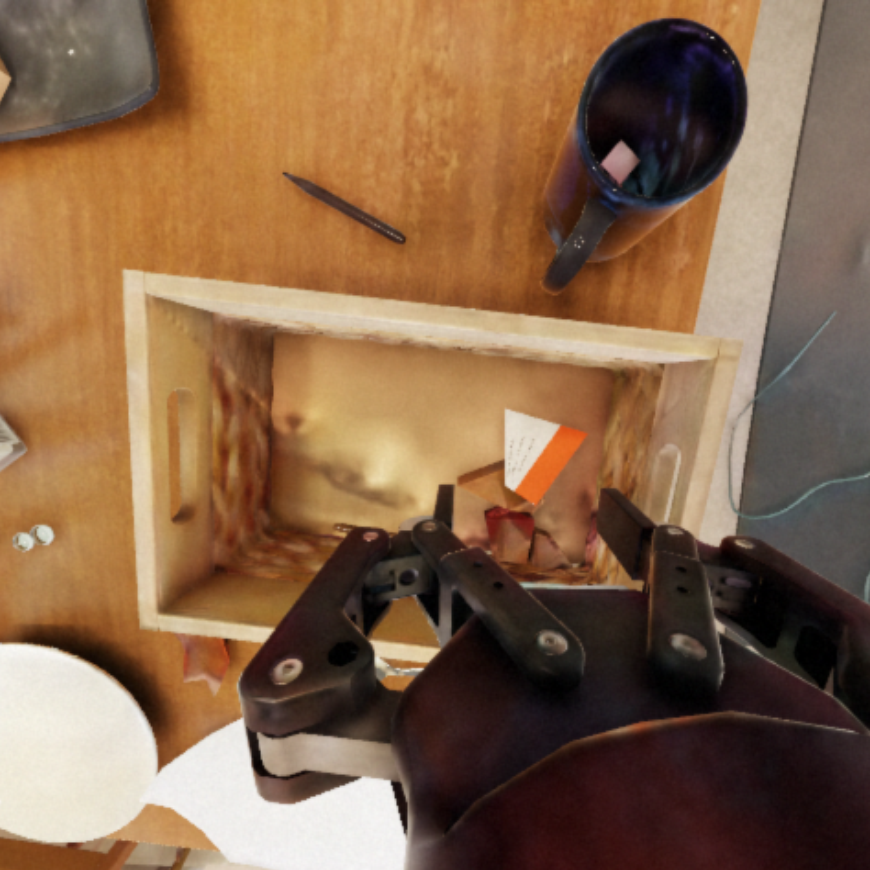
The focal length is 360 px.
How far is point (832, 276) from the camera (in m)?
0.993
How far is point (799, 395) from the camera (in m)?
1.053
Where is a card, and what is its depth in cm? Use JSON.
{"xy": [524, 445], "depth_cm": 27.5}
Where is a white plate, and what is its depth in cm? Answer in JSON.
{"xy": [17, 740], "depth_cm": 35.6}
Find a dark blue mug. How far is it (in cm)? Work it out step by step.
Position in the image: (650, 90)
Edge pixels: (565, 135), (704, 189)
Size in pixels = √((704 - 565)² + (189 - 135)²) = 149 px
True size ≈ 7.7 cm
Depth = focal length · true size / size in pixels = 360 · 7.7 / 149 = 18.6 cm
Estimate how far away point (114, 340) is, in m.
0.295
